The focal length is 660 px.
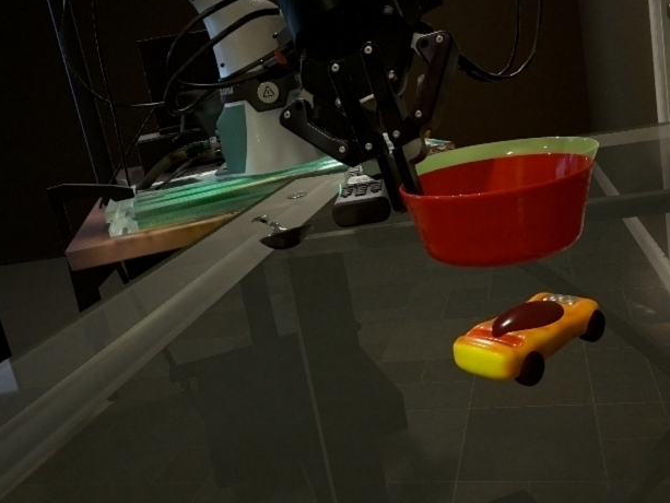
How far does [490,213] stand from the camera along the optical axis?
36.5 cm

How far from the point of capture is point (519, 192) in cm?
35.7

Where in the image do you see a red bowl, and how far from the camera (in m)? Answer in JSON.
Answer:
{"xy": [486, 213], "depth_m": 0.365}

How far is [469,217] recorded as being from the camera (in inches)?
14.55

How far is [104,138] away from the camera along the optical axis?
1.185m

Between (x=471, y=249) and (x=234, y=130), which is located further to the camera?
(x=234, y=130)

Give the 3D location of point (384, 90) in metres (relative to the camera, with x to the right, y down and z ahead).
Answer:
(0.031, -0.103, 0.423)

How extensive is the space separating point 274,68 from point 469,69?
0.169 meters

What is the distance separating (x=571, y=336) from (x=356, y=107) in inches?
8.83

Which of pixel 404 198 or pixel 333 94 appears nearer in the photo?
pixel 404 198

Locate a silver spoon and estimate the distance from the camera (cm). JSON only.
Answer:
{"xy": [270, 241], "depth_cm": 50.2}

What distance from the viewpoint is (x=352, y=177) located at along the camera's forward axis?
64.4 cm

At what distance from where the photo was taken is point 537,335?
249 millimetres

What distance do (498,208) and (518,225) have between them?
1.6 cm

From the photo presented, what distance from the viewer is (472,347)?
248 millimetres

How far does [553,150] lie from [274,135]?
15.93 inches

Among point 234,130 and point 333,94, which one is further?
point 234,130

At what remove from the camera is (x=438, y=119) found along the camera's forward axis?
433mm

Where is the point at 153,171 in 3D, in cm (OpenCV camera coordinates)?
(-28.6, -12.7, 105.1)

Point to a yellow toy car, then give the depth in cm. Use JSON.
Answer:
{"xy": [539, 318], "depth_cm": 25.7}
